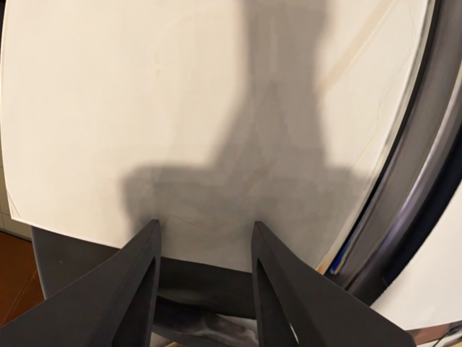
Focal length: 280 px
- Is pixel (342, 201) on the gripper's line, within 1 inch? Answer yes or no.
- no
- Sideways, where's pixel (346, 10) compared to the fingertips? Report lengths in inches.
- 1.9 inches to the right
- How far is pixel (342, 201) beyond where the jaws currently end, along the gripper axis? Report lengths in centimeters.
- 0.6 centimeters
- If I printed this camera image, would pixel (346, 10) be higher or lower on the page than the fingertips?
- higher
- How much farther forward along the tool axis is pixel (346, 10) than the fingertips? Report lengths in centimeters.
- 1.3 centimeters
